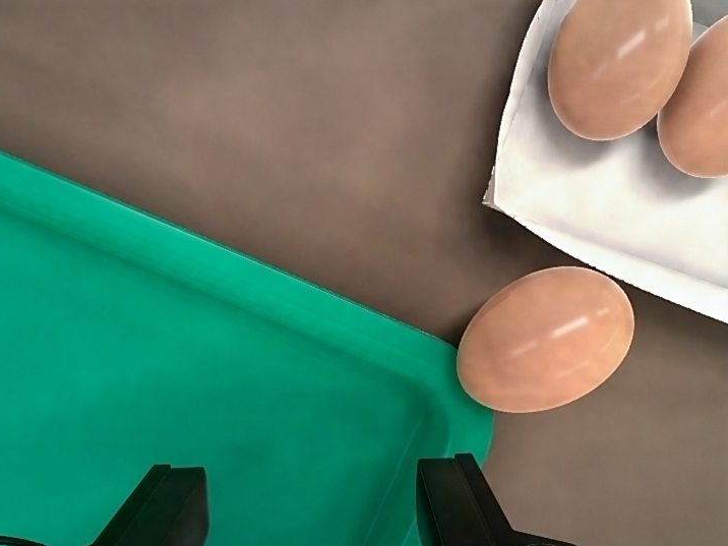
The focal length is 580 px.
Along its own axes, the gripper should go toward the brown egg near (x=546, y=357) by 6.9 cm to the right and 3.5 cm up.
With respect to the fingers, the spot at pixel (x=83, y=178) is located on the left.
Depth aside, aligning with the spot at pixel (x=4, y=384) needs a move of 12.1 cm to the left and 1.3 cm up.
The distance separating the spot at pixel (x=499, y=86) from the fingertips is 15.7 cm.
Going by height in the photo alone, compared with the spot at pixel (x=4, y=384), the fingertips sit lower.
